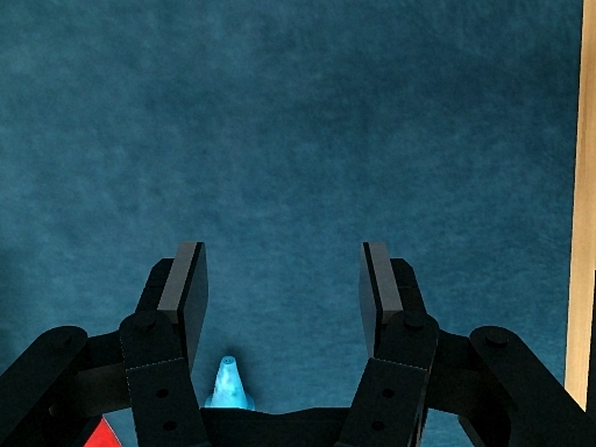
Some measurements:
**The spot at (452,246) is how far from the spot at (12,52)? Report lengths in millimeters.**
Around 247 millimeters

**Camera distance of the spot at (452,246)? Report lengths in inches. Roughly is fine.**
Around 14 inches

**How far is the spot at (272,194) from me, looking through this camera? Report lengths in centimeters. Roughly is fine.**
Around 35 centimeters

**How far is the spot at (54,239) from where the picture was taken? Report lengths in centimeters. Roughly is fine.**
Around 36 centimeters

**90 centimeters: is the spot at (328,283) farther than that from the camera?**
No

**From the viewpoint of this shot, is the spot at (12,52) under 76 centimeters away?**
Yes

